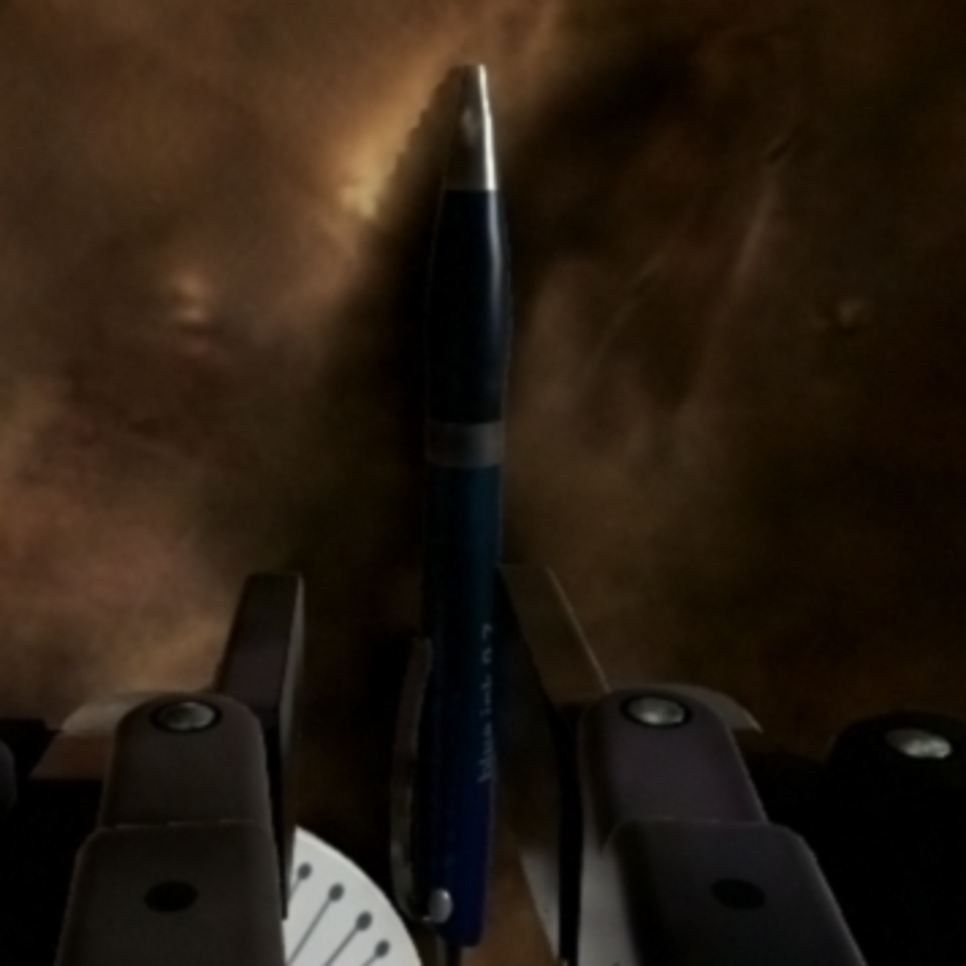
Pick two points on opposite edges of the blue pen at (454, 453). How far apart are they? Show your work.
Real span ≈ 12.9 cm
Opposite edges: (436, 954), (468, 65)
Span in pixels = sqrt((468 - 436)^2 + (954 - 65)^2) = 890 px
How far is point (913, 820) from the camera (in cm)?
8.2
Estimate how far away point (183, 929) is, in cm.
6.2
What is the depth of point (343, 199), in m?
0.151
